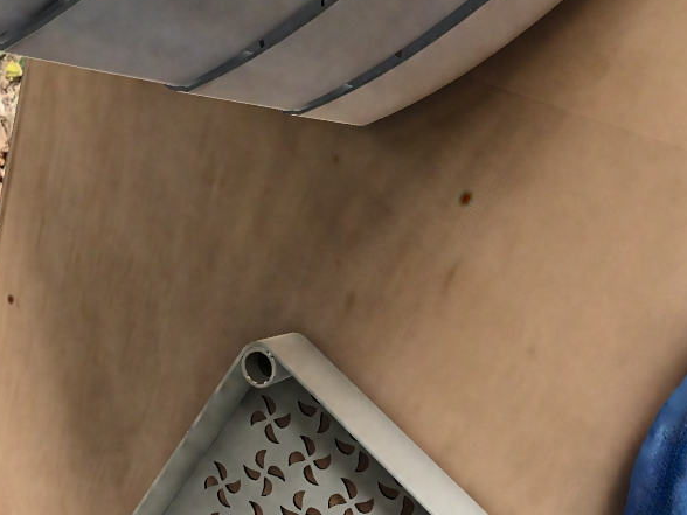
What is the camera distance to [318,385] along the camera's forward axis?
0.803ft

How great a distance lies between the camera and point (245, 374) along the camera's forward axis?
253 mm

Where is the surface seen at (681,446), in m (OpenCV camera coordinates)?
(0.094, 0.053, 0.184)

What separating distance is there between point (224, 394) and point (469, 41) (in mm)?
161

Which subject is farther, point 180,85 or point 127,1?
point 180,85

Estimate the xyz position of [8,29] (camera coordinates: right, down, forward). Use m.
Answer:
(-0.059, -0.040, 0.117)

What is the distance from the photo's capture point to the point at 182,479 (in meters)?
0.301

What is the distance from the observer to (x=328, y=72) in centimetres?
18.3

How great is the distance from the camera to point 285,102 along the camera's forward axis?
0.644 feet

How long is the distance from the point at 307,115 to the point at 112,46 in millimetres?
88

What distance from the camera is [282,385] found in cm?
27.5

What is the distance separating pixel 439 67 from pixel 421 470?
140mm

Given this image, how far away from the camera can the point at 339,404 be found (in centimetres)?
24.3

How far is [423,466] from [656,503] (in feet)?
0.259

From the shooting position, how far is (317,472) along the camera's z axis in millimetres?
270

